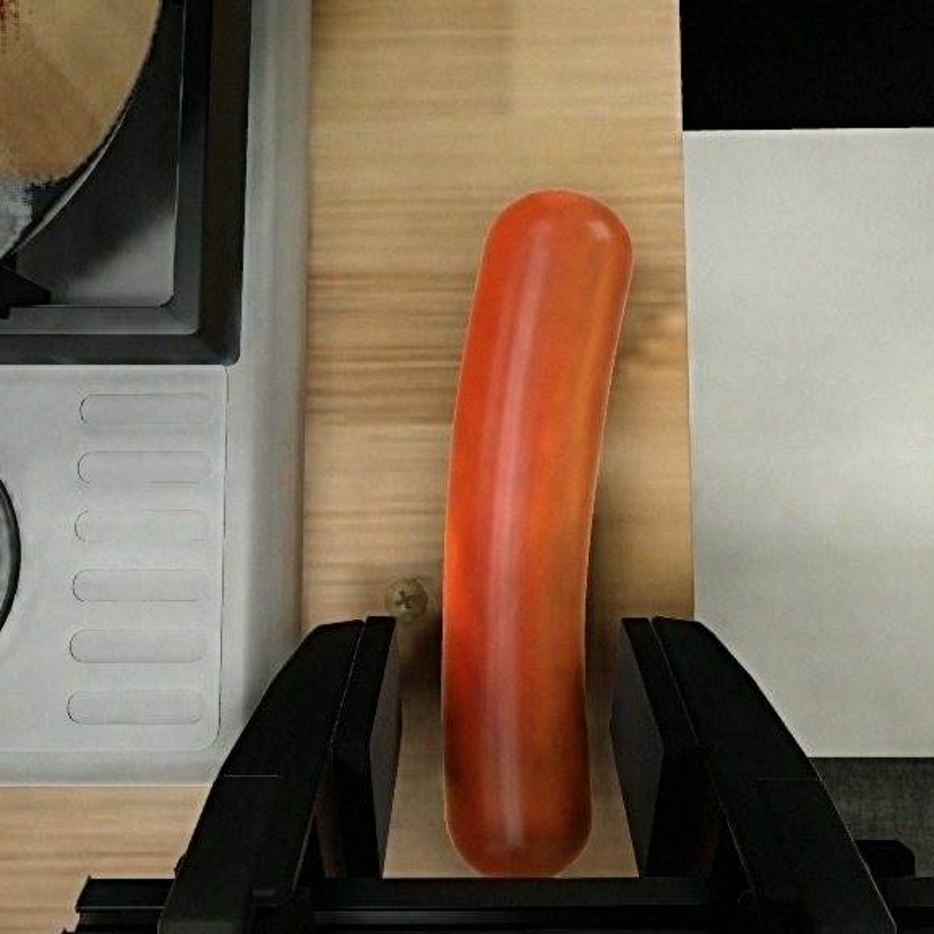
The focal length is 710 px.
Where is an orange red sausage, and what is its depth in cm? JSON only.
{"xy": [518, 579], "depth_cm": 10.6}
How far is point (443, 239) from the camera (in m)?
0.135
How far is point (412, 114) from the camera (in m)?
0.138
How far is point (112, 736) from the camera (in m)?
0.116
